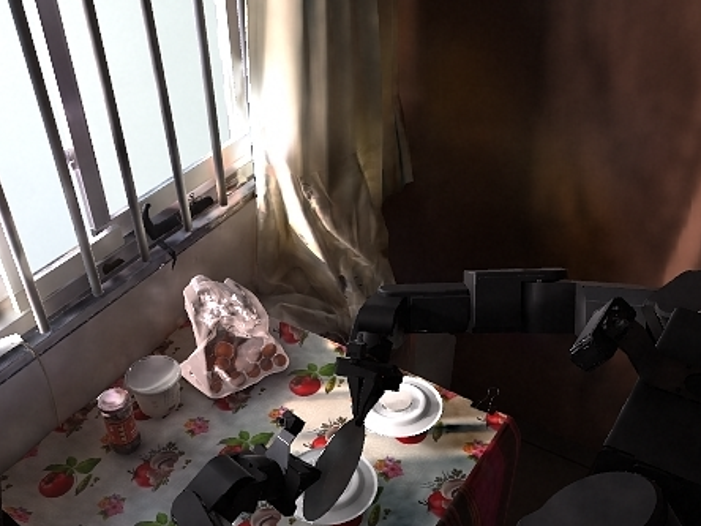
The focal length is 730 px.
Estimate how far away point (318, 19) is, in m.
1.48
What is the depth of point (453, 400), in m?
1.55
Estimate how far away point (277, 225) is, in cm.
186.1
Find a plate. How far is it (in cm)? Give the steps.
Location: (341, 449)
Edge pixels: (308, 521), (355, 426)
Apparent span = sqrt((355 - 308)^2 + (521 - 426)^2) = 106 px
Real span: about 16.9 cm
Distance from the camera = focal length * real span / apparent span = 730 * 16.9 / 106 = 116.4 cm
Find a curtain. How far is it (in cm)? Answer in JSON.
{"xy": [302, 59], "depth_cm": 151.4}
